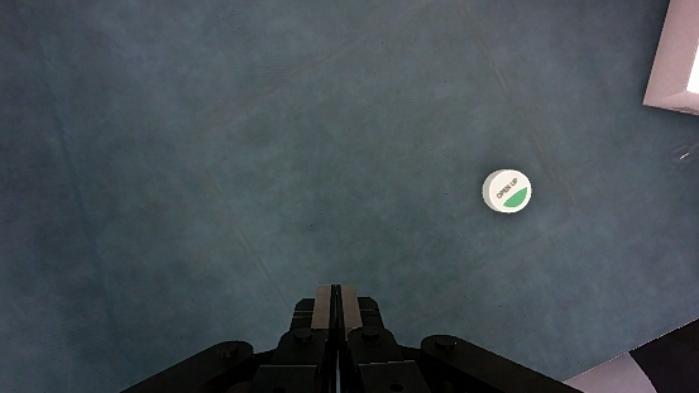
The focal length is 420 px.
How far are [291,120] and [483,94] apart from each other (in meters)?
0.142

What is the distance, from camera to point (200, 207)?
31.1cm

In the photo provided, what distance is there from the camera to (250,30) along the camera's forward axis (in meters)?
0.306

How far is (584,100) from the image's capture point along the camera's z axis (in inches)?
12.50

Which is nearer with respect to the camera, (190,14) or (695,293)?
(190,14)

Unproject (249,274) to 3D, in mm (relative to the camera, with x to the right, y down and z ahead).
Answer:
(-75, 59, 315)

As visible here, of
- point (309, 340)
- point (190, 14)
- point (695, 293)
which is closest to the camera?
point (309, 340)

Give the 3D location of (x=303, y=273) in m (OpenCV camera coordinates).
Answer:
(-0.034, 0.058, 0.316)

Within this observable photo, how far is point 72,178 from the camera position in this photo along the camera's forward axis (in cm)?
30.7

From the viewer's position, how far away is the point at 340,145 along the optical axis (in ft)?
1.026

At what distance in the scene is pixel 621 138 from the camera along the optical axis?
32.0cm

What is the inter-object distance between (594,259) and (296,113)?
249 mm

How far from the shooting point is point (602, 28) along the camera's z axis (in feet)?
1.034

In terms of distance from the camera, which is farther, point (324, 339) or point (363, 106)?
point (363, 106)

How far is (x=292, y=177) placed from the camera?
31.3 centimetres

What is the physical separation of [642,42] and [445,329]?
255 millimetres

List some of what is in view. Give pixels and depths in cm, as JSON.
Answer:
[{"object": "small white cylinder", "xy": [501, 187], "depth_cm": 30.4}]

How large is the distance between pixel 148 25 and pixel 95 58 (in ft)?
0.148
